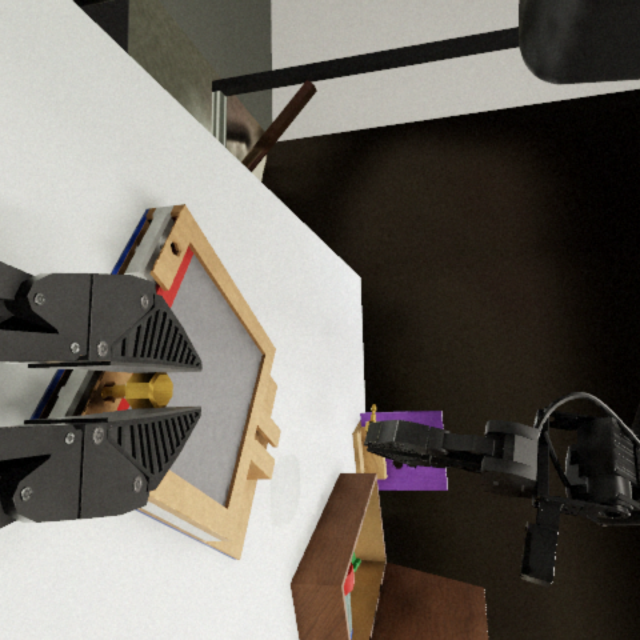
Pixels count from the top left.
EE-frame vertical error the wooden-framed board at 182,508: 6 centimeters down
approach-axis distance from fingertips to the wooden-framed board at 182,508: 5 centimeters
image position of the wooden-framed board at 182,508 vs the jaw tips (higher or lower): lower
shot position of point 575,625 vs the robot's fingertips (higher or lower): lower
